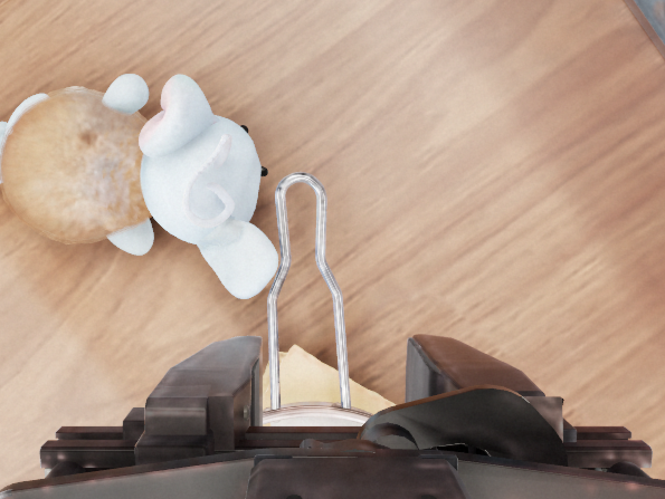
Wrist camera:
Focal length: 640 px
**Question:** What's the depth of the point at (438, 75) in this frame?
**Answer:** 213 millimeters

**Question:** Find the distance between the point at (438, 75) and the silver metal vessel at (311, 413).
**Answer:** 116 millimeters

**Question:** Find the distance between the silver metal vessel at (311, 413) and the camera.
**Answer:** 175 millimeters

**Question:** Depth to the point at (209, 450), please.
**Answer:** 97 millimeters

**Question:** Range to the point at (362, 145)?
**Answer:** 211 millimeters

**Question:** Which is further off, the point at (300, 297) or the point at (316, 408)?
**Answer:** the point at (300, 297)

**Question:** Estimate depth: the point at (477, 90).
**Answer:** 213 millimeters

